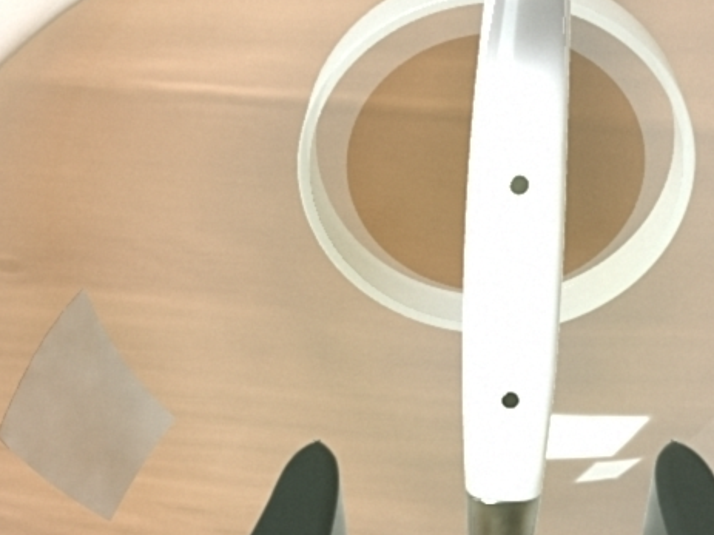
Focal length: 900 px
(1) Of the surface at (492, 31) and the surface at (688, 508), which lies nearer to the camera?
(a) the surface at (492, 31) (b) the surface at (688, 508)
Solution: (b)
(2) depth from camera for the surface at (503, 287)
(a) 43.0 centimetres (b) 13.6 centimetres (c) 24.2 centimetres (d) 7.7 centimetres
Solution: (b)
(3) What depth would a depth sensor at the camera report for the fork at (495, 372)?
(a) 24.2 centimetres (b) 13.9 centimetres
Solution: (b)
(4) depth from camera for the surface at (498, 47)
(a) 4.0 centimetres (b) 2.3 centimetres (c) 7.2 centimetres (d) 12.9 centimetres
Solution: (d)
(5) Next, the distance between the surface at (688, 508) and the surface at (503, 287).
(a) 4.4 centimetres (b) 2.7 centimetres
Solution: (a)
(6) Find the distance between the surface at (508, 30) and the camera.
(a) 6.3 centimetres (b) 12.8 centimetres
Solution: (b)
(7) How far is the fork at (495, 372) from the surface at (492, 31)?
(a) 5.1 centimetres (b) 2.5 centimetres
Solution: (a)
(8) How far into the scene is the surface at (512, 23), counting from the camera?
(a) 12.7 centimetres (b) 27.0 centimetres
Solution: (a)
